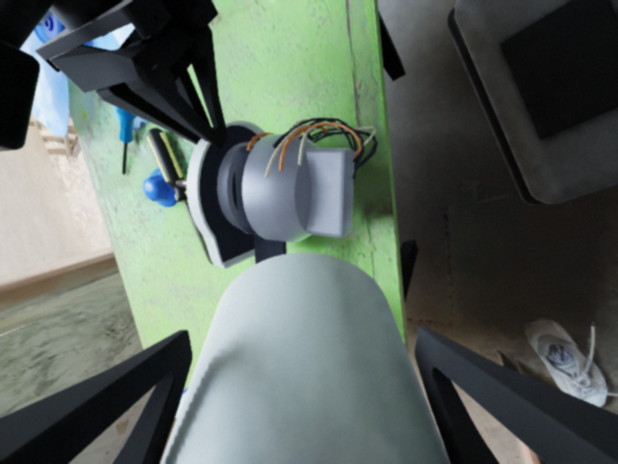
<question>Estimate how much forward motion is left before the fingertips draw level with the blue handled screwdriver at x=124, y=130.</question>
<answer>Roughly 31.9 centimetres.</answer>
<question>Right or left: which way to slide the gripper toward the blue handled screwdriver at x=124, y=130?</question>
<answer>Left.</answer>
